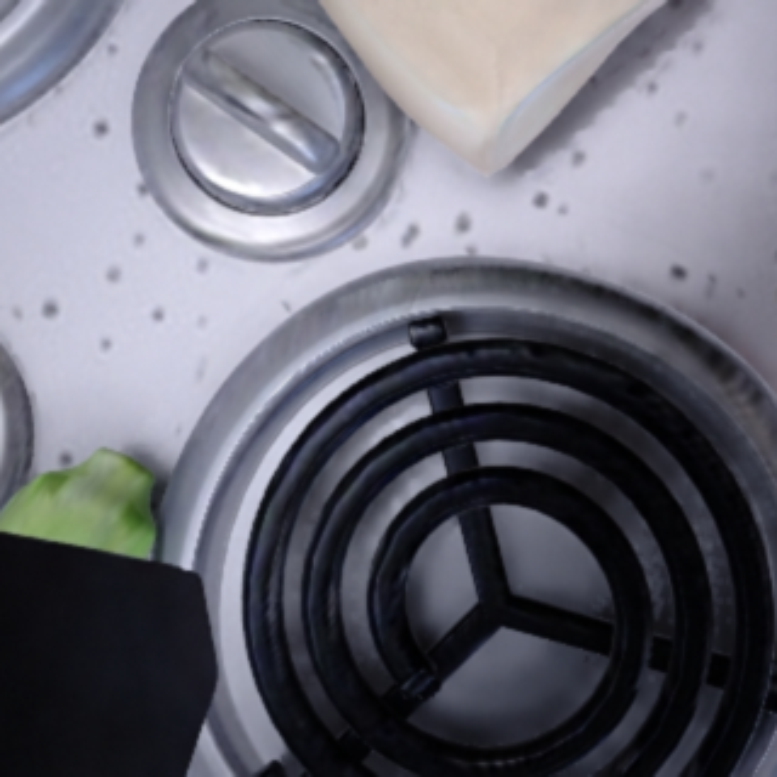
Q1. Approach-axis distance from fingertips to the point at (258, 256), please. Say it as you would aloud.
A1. One hundred twenty-six millimetres

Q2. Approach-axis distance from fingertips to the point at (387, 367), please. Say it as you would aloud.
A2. One hundred three millimetres

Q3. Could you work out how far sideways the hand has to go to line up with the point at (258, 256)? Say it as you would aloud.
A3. Left by fifty-one millimetres

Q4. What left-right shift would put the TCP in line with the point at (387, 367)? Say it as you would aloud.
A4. Left by twenty-four millimetres

